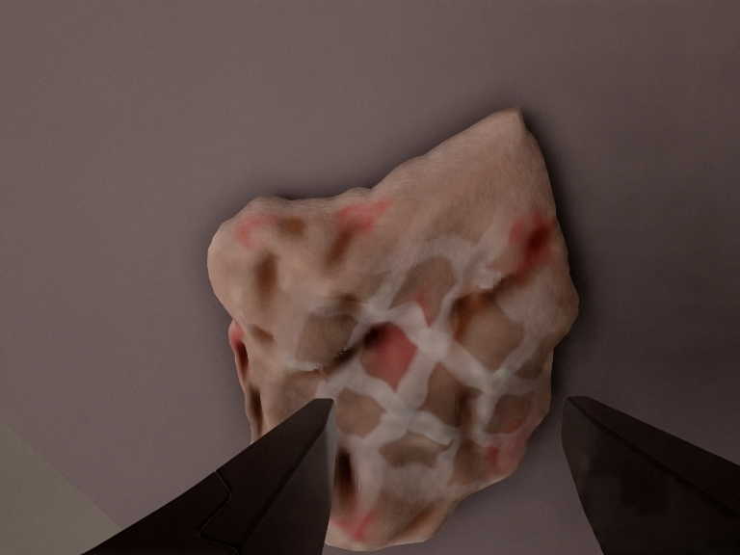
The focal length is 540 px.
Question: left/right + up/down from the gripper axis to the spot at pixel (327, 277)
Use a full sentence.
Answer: Getting the TCP in line with the spot at pixel (327, 277) takes 1.0 inches left and 1.0 inches up.

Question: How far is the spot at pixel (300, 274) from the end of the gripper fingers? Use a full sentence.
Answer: The separation between the fingertips and the spot at pixel (300, 274) measures 1.8 inches.

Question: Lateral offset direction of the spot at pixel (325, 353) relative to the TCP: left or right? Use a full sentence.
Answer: To grasp the spot at pixel (325, 353), the jaws have to slide left.

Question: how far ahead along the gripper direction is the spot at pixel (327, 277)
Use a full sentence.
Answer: Along where the gripper points, the separation between its tips and the spot at pixel (327, 277) is 0.6 inches.

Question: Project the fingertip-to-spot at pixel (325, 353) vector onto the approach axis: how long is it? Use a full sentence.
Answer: Along where the gripper points, the separation between its tips and the spot at pixel (325, 353) is 0.6 inches.

